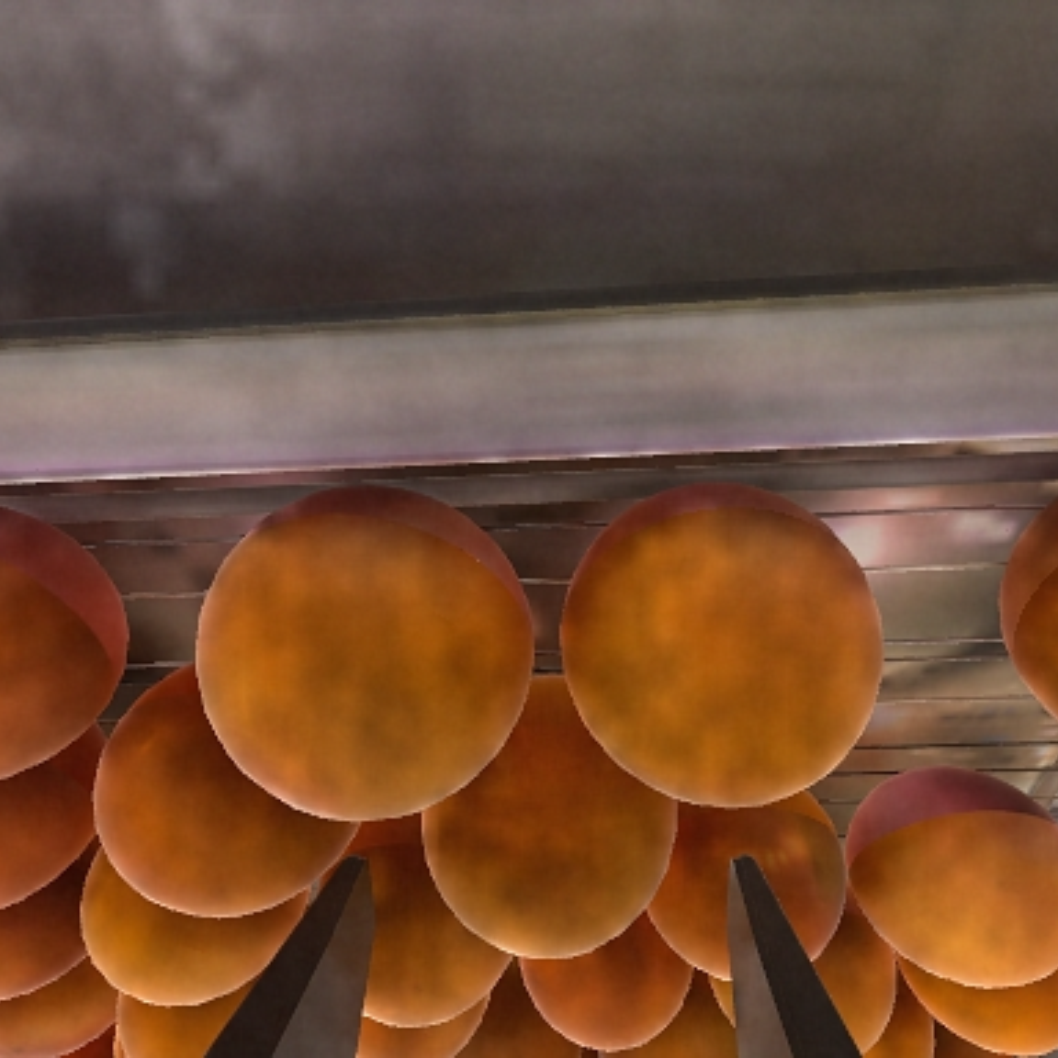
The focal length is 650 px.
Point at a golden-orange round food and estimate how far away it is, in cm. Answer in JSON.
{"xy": [1007, 877], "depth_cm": 10.2}
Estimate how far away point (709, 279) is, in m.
0.090
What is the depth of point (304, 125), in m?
0.079
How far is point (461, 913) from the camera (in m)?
0.089
